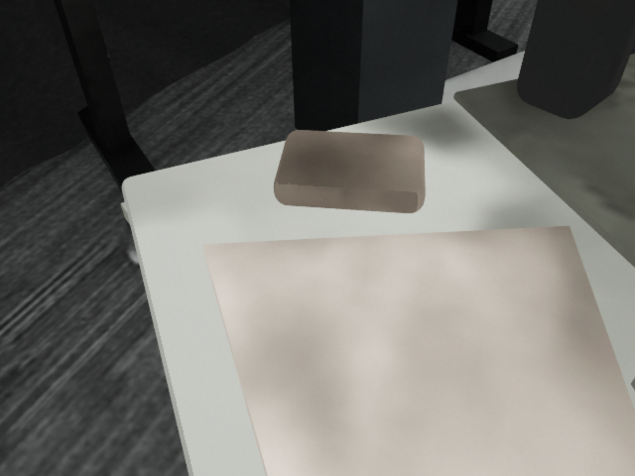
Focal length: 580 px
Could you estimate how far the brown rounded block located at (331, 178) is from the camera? 18.8 cm, roughly.
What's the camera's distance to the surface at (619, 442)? 12.5 cm or so.
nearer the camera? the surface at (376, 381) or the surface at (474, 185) Going with the surface at (376, 381).
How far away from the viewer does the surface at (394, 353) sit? The depth is 14.2 cm.
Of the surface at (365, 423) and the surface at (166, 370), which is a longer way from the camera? Looks like the surface at (166, 370).
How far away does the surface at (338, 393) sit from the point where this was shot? About 13.4 cm from the camera.
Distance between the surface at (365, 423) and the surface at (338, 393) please My estimate is 1.0 cm.
